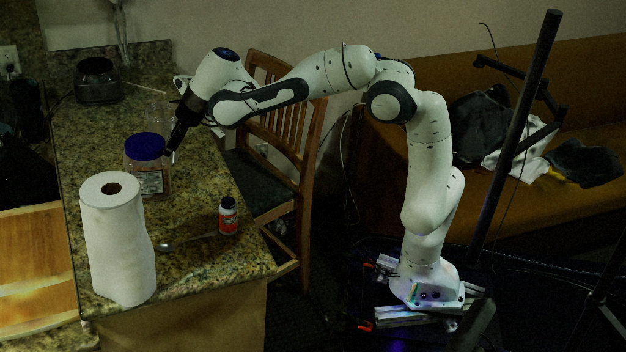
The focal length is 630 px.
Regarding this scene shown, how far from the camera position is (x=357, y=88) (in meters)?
1.540

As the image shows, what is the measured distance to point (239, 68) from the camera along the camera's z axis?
5.243ft

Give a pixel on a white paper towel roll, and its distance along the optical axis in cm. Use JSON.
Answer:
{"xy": [111, 250], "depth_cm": 143.5}

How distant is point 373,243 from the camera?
82.82 inches

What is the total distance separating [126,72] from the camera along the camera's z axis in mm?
2439

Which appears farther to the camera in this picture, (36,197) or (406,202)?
(36,197)

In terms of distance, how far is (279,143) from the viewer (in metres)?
2.587

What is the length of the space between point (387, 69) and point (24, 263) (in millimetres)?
1111

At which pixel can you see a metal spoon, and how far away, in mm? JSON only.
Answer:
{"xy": [168, 248], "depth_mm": 1690}

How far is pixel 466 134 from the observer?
2954 millimetres

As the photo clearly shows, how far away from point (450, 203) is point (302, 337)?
4.283 feet

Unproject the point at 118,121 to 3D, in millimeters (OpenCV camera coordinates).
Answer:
(-667, -188, 2164)

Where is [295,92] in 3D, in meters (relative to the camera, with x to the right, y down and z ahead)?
(-0.041, -0.199, 1.503)

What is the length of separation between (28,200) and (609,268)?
62.97 inches

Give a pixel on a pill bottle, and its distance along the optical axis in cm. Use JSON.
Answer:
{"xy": [228, 220], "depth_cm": 171.7}

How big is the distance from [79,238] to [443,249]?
1143 millimetres

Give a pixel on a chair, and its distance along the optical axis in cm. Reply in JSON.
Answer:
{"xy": [282, 196], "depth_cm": 247.2}

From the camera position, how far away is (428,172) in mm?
1565

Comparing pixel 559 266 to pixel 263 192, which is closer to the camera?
pixel 559 266

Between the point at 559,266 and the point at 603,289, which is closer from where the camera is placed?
the point at 603,289

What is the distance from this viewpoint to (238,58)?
1.602 m
